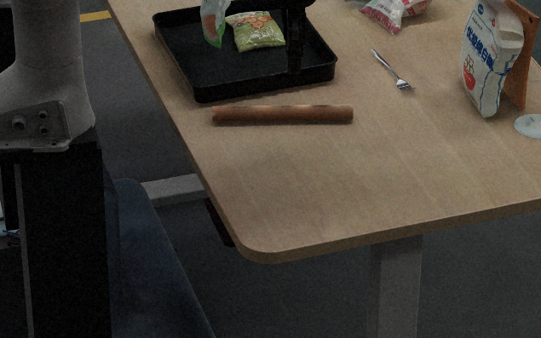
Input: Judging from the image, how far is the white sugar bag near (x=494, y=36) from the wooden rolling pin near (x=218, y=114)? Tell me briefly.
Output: It's about 50 centimeters.
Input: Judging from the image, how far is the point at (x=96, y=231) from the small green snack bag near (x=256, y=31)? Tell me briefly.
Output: It's about 49 centimeters.
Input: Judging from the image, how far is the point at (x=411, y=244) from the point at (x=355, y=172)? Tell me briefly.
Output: It's about 22 centimeters.
